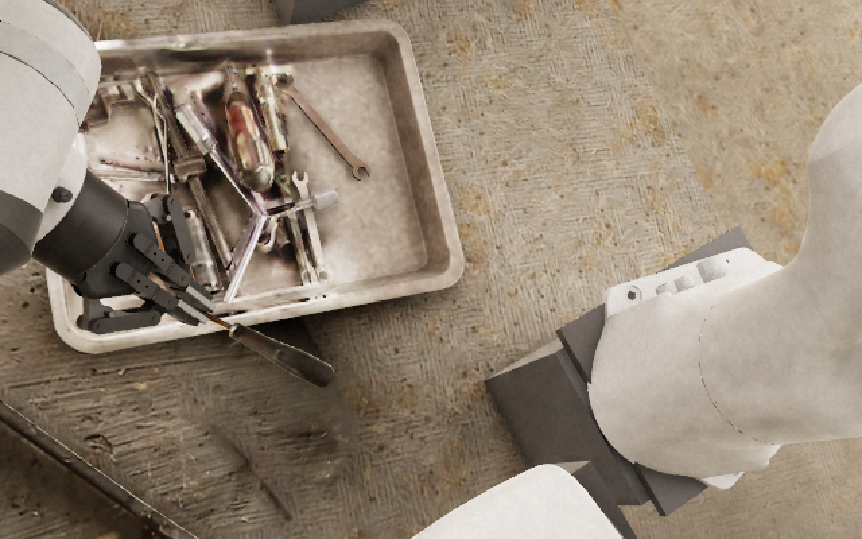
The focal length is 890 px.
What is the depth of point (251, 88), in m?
0.91
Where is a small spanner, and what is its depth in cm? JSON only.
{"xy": [295, 94], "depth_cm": 91.6}
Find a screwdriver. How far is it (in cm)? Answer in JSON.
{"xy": [249, 130], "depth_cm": 86.1}
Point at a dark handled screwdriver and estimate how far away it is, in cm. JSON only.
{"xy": [280, 353], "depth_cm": 76.4}
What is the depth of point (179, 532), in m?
0.76
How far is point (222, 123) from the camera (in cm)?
89.3
